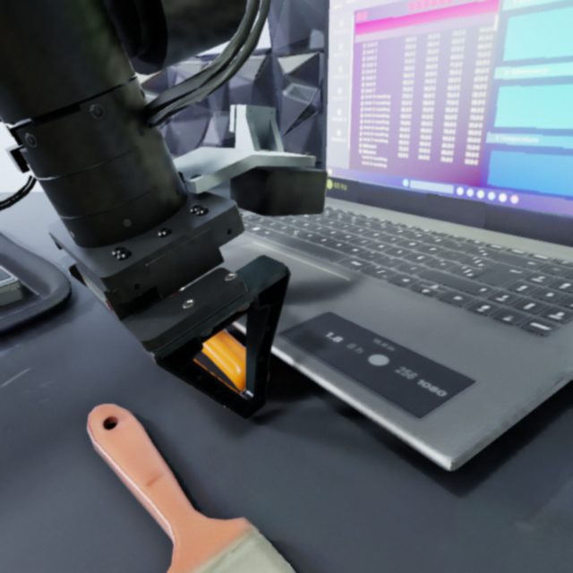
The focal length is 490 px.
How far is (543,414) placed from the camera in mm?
230

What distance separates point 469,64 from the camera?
0.390 m

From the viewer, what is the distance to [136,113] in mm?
197

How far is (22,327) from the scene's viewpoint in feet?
1.167

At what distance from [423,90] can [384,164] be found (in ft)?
0.254

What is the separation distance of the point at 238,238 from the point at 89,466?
0.808 ft

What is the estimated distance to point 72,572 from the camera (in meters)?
0.178

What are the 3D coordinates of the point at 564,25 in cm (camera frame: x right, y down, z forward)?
(18.8, -17.7, 32.9)

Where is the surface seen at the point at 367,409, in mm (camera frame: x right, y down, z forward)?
(34, 51, 202)

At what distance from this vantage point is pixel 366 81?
0.479 meters

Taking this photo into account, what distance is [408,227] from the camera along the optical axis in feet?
1.353

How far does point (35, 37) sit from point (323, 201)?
0.485 ft

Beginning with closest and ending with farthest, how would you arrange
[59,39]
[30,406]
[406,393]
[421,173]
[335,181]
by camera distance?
[59,39] → [406,393] → [30,406] → [421,173] → [335,181]

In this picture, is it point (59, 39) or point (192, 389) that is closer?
point (59, 39)

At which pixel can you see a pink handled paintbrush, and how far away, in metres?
[214, 545], 0.169 metres

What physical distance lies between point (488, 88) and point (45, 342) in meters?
0.383

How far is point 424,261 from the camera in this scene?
33.9cm

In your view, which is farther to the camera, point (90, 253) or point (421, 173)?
point (421, 173)
